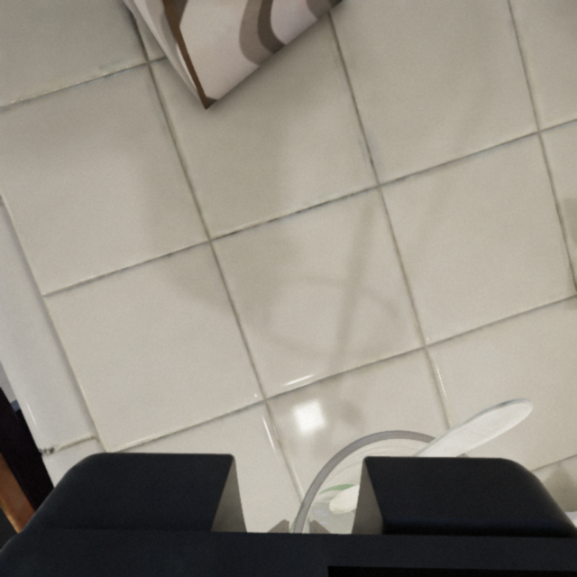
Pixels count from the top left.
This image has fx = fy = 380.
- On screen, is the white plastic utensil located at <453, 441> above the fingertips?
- Yes.
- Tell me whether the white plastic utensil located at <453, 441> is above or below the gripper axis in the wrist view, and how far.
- Shift 3.3 centimeters up to line up.
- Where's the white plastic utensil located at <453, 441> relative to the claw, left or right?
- Going by the photo, right.
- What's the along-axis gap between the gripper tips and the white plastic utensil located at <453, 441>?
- Approx. 1.0 centimeters.
